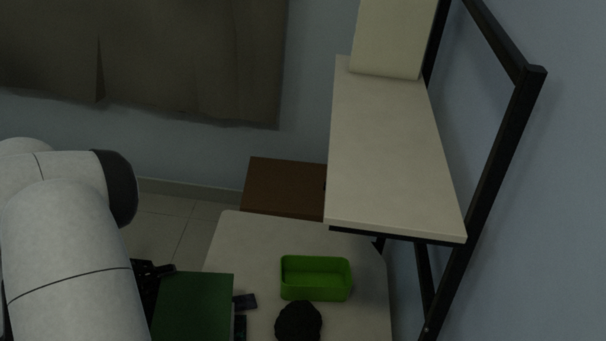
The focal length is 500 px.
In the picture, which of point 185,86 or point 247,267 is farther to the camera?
point 185,86

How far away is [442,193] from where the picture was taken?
28.72 inches

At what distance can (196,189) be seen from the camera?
2537mm

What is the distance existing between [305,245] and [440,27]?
0.643 metres

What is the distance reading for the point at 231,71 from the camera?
2.055 meters

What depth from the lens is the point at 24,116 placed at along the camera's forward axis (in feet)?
7.840

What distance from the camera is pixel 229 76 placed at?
206.4 centimetres

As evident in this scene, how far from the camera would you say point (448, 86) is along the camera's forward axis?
1049 millimetres

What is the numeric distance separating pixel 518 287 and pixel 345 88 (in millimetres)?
516

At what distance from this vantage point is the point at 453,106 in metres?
0.993

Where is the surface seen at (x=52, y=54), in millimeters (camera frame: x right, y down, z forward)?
(-1031, -479, 2072)

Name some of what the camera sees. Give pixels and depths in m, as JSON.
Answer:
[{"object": "dark rectangular slab", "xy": [244, 303], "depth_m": 1.152}, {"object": "green basket", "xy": [316, 272], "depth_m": 1.263}]

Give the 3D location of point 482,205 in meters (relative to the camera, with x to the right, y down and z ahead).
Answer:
(0.230, 0.045, 0.647)

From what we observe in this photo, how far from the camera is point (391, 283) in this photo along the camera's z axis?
1.360m

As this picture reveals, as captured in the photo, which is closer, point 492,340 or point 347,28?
point 492,340

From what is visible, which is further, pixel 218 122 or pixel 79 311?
pixel 218 122

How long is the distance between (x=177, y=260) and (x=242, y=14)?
1085 millimetres

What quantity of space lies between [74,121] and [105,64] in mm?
445
